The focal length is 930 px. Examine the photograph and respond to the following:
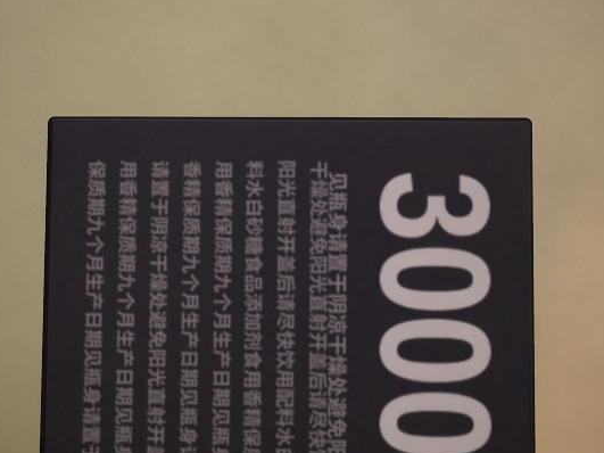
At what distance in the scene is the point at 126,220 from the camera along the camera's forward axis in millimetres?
90

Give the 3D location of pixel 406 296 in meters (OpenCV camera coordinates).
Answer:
(0.010, 0.007, 0.090)

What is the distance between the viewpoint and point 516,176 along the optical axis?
0.091m

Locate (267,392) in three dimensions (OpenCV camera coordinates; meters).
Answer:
(-0.003, 0.016, 0.089)

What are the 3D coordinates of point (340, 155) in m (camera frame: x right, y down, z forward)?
(0.004, -0.007, 0.091)

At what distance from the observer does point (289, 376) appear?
8.9 cm

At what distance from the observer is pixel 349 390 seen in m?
0.089

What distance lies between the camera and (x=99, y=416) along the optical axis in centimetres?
8.9

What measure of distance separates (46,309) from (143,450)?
17mm

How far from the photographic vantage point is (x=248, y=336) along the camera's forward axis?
0.089 m

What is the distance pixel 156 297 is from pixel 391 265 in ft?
0.075

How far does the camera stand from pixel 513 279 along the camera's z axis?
9.0 cm

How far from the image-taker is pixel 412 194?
0.090 metres

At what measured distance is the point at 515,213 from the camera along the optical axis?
0.297ft

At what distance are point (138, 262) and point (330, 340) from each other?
2.0 centimetres

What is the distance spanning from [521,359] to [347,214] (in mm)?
21
